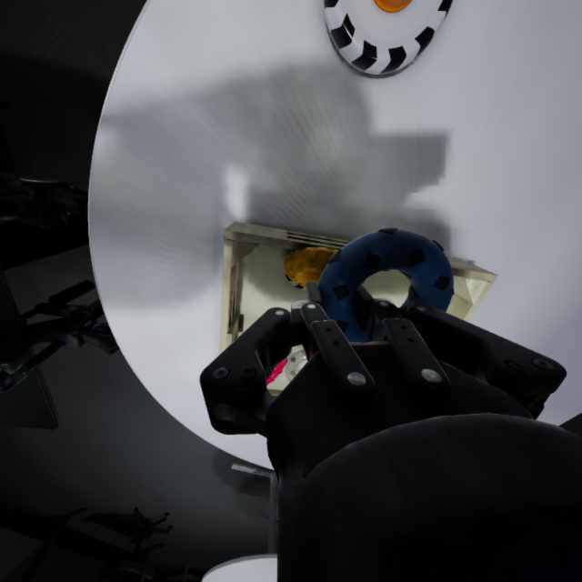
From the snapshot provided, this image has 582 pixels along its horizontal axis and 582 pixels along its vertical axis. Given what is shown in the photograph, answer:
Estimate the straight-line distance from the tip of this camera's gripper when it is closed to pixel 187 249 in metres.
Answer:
0.20

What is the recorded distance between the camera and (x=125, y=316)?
0.31 m

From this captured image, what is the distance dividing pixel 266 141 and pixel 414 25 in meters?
0.14

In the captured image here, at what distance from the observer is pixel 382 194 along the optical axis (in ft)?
0.83

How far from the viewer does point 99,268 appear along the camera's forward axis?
11.06 inches

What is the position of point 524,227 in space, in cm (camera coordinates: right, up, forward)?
(29.0, 7.9, 27.5)

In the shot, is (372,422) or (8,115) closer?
(372,422)

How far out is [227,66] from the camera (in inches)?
7.92

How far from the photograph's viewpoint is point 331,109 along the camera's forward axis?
0.713 feet

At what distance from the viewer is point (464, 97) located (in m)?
0.22

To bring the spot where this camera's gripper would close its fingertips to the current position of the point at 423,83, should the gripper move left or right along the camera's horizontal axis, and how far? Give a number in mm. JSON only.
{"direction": "right", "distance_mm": 94}

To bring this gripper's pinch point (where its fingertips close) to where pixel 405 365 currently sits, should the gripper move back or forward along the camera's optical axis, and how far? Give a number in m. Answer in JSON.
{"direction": "back", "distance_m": 0.093}

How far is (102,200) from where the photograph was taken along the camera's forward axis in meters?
0.25

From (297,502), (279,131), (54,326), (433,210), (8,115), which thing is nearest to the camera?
(297,502)

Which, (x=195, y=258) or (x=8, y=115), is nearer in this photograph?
(x=195, y=258)

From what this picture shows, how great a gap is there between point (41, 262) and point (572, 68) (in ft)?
6.94

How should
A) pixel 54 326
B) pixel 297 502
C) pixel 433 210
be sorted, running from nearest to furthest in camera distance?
pixel 297 502 < pixel 433 210 < pixel 54 326

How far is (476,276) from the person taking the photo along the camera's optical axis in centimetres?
24.3

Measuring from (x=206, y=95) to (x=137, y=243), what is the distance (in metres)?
0.18

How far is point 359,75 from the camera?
0.677 ft

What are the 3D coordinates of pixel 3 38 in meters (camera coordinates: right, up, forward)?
(-1.209, 1.060, 0.928)

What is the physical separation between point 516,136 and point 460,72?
93 millimetres

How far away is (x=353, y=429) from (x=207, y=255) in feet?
0.86

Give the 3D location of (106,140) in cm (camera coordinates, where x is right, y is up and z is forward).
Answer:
(-18.5, 15.2, 22.2)

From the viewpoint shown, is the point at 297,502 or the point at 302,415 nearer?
the point at 297,502

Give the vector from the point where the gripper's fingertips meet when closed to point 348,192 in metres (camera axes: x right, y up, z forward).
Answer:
(0.034, 0.113, 0.079)

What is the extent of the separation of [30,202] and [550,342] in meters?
0.82
